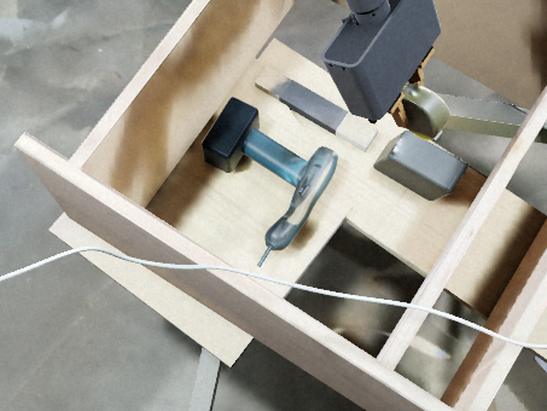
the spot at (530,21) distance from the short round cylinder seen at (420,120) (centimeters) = 28.5
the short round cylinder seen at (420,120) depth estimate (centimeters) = 94.3
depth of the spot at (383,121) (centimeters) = 129.5
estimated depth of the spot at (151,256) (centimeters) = 108.6
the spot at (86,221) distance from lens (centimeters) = 116.5
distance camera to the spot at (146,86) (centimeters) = 100.7
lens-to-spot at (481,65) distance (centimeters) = 126.6
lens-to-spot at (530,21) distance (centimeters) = 111.2
